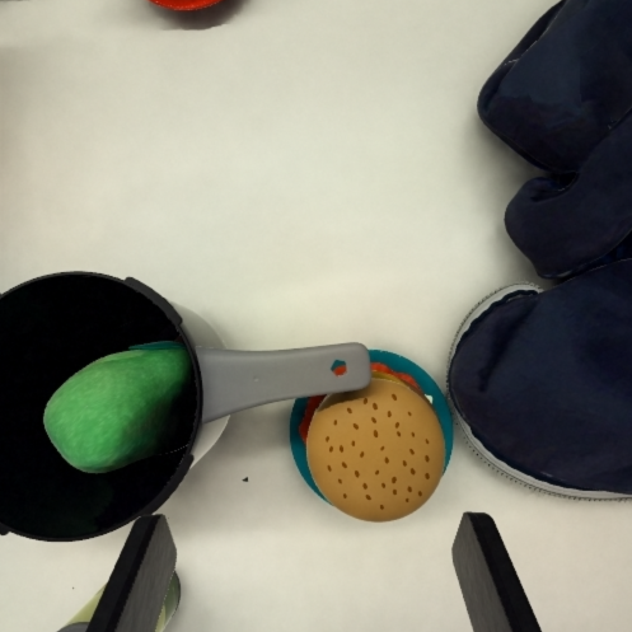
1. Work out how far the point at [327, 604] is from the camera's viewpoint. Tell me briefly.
About 22.1 centimeters.
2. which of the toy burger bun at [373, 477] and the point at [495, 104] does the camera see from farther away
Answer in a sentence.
It would be the point at [495, 104].
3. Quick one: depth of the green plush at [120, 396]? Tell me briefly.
About 18.1 centimeters from the camera.
